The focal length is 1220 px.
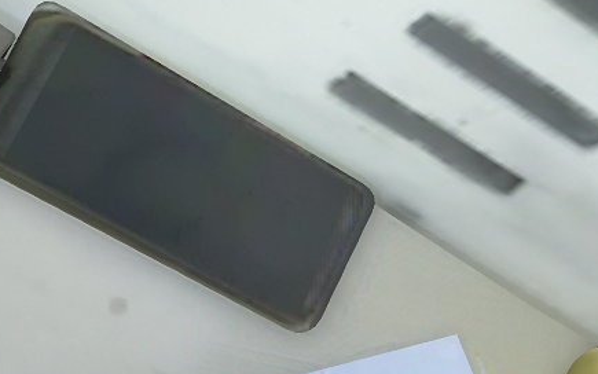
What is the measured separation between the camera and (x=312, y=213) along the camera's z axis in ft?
1.877

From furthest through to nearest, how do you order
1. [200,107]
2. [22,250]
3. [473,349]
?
1. [473,349]
2. [200,107]
3. [22,250]

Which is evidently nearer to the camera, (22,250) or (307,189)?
(22,250)

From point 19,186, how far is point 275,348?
133 millimetres

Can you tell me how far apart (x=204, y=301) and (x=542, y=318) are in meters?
0.185

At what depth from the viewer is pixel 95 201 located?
529 millimetres

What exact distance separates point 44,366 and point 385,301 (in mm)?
166

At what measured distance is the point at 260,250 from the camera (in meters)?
0.555

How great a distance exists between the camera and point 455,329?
1.967ft

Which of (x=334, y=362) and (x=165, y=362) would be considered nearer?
(x=165, y=362)

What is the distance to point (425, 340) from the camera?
1.937 feet

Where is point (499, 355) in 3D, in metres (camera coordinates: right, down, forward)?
(0.100, 0.084, 0.606)

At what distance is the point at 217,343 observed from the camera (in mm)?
545

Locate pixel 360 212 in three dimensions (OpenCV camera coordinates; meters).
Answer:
(0.029, 0.012, 0.583)

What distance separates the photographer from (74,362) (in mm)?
516

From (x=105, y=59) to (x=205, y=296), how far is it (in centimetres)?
11.4

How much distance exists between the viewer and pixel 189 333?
54.0 centimetres

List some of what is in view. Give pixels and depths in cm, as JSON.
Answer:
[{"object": "black phone", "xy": [285, 228], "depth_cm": 56.4}]
